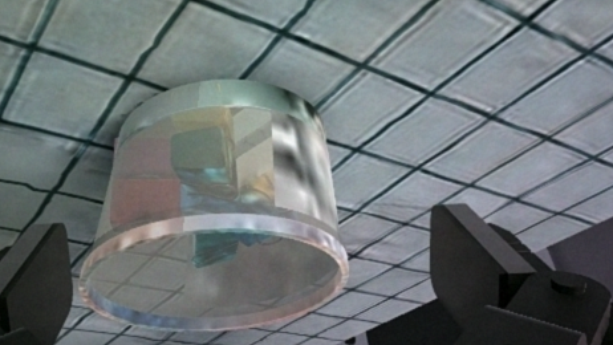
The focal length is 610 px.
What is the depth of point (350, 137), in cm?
27.9
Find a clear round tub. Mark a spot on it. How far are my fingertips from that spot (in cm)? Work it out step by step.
Where the fingertips would meet: at (249, 241), depth: about 14.9 cm
Clear round tub: at (222, 147), depth: about 21.6 cm
Ahead = object depth - fingertip depth = 21.6 - 14.9 = 6.7 cm
Right of the fingertips: about -0.8 cm
Down from the fingertips: about -1.8 cm
Total distance = sqrt(ahead^2 + right^2 + down^2) = sqrt(6.7^2 + (-0.8)^2 + (-1.8)^2) = 7.0 cm
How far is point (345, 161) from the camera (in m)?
0.29
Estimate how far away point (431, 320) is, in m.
0.66
